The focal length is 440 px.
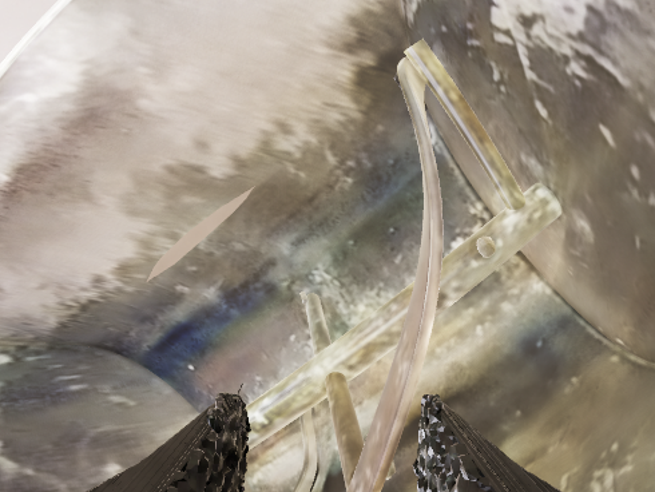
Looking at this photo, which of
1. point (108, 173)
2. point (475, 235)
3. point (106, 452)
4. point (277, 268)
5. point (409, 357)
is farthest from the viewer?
point (277, 268)

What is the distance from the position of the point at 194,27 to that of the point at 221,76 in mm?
49

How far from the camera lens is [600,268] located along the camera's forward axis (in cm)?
30.9

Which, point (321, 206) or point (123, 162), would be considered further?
point (321, 206)

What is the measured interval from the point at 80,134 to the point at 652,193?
0.33 m

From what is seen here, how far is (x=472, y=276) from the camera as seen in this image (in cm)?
31.7

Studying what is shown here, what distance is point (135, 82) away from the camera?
23.0 cm

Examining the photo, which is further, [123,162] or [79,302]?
[79,302]

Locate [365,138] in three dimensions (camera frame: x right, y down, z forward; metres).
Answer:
(0.039, -0.110, 0.439)

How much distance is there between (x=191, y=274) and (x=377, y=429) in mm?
315

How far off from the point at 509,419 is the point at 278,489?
29.8 centimetres

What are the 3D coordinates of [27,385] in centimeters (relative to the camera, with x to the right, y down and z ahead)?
(-27.4, 12.3, 32.0)

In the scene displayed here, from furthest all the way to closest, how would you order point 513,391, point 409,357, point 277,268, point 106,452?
point 277,268 > point 513,391 > point 106,452 > point 409,357

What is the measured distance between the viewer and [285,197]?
17.48 inches

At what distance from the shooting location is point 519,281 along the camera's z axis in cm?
48.2

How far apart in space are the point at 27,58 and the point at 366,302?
0.43m

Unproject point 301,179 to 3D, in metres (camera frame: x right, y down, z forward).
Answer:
(-0.026, -0.067, 0.438)

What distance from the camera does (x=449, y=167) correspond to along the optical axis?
0.49 meters

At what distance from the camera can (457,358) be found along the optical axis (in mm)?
476

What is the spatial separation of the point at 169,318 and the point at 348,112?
0.30 m

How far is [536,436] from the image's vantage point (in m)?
0.35

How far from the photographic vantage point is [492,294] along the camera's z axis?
1.602ft

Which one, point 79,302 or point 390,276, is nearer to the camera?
point 79,302
